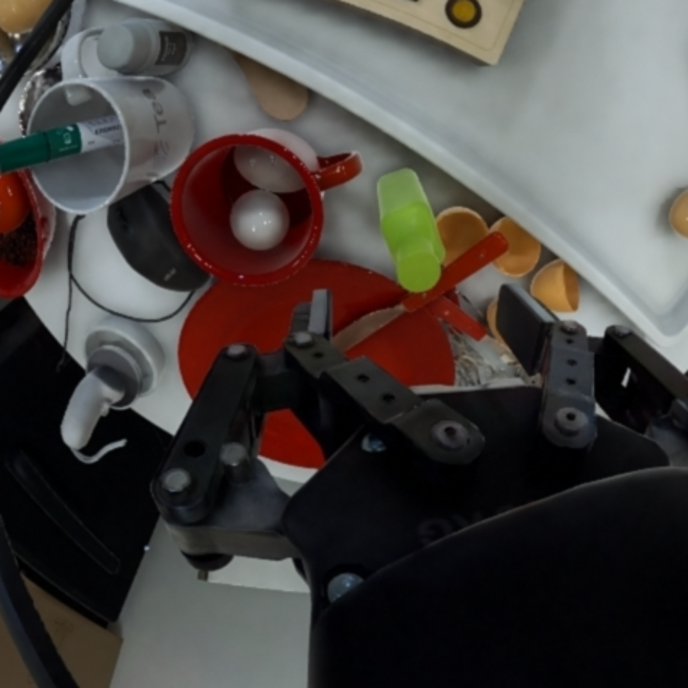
Of the two, the red-handled knife at pixel <482, 247> and the small white bottle at pixel <145, 36>, which is closest to the camera? small white bottle
Which of pixel <509, 513> or the green bottle at pixel <427, 249> is the shorter distance from the camera? pixel <509, 513>
In this picture, how far from the camera is pixel <123, 483>? In centimetres, please. Digits only. 78.9
